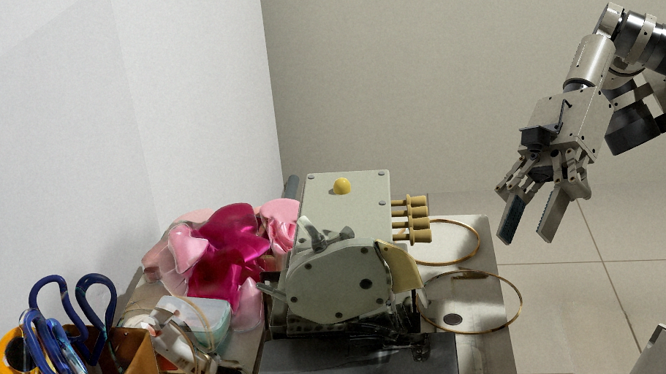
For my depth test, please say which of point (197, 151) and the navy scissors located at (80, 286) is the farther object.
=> point (197, 151)
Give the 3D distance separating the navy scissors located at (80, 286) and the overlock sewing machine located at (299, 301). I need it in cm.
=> 24.8 cm
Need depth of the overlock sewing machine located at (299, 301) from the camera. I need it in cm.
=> 84.5 cm
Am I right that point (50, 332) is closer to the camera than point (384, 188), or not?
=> yes
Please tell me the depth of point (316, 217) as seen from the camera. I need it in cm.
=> 93.2 cm
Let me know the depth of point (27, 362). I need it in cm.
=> 81.8 cm
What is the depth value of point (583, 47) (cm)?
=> 93.6 cm
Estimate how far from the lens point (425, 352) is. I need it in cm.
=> 87.0 cm
